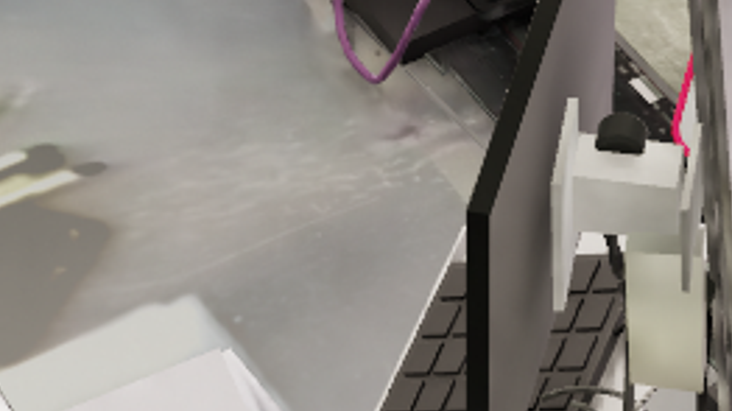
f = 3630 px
1. how much deeper in the frame is the spot at x=378, y=1 than the spot at x=599, y=166
Give it in metres.
About 1.05 m.
2. how much deeper in the frame is the spot at x=124, y=219 than the spot at x=540, y=194
Give it in metres.
About 0.96 m.
3. how about the spot at x=406, y=275, is it farther than 4 m from the camera
Write 1 for yes and 0 for no.
0
4. How far does the spot at x=51, y=267 lie from the point of view of this shot in metres?
About 2.64 m.
5. The spot at x=291, y=247 is how far from the camera in metres?
About 2.63 m.
6. dist the spot at x=406, y=275 to the spot at x=124, y=219 in metres?
About 0.22 m.
7. How far apart are the spot at x=51, y=267 and the spot at x=291, y=247 in real space, point to point in metres?
About 0.18 m.
